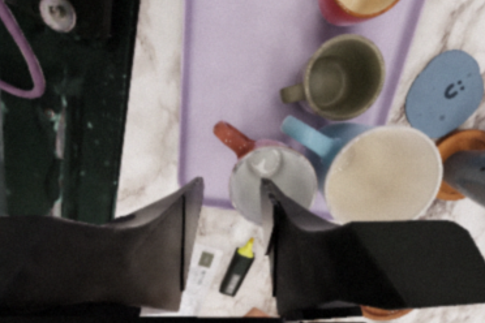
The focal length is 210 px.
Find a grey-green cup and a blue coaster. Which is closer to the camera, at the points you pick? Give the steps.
Grey-green cup: at (357, 78), depth ≈ 20.0 cm
Blue coaster: at (456, 81), depth ≈ 22.3 cm
Comparison: 20.0 < 22.3
Closer to the camera: grey-green cup
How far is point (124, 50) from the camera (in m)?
0.21
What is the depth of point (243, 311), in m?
0.32
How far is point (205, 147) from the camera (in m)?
0.24
